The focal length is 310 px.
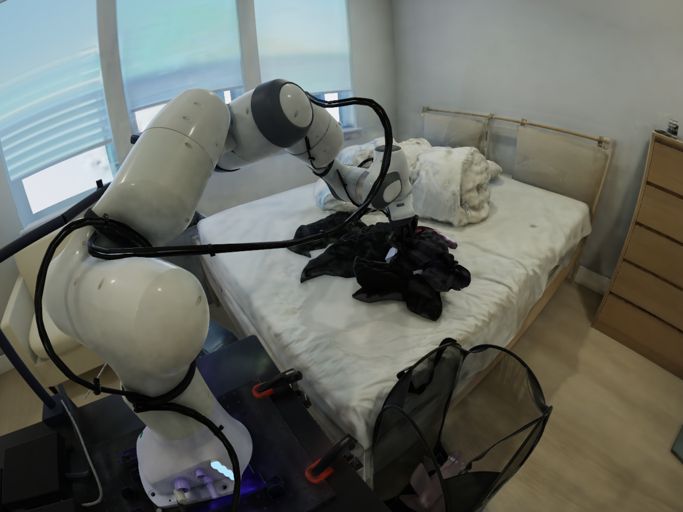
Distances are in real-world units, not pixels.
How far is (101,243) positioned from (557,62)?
8.112 ft

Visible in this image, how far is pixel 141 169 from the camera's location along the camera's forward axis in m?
0.272

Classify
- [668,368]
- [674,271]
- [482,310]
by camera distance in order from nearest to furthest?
[482,310] < [674,271] < [668,368]

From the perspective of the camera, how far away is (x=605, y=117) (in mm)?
1376

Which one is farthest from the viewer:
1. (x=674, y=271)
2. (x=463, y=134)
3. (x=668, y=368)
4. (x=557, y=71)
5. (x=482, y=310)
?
(x=463, y=134)

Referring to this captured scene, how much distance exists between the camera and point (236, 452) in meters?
0.403

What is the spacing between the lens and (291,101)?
0.377 m

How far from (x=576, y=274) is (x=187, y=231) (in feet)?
8.942

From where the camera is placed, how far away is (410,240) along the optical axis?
3.101 feet

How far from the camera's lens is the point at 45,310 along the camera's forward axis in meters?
1.237

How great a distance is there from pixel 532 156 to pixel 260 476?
2283 mm

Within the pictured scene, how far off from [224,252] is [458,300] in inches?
33.30

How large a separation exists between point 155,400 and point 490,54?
8.768 ft

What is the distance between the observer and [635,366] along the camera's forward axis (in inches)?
47.14

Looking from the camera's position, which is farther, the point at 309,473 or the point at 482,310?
the point at 482,310

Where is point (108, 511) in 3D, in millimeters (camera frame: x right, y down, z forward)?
(-424, 466, 319)

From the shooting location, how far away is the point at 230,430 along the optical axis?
0.405 metres

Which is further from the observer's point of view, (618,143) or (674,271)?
(618,143)

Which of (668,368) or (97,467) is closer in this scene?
(97,467)

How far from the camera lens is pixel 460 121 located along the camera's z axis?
7.342ft

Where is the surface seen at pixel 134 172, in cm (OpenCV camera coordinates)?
(-21.5, -8.7, 26.9)

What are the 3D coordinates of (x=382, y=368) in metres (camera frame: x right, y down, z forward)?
(0.104, 0.283, 0.751)

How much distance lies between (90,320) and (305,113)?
35.6cm
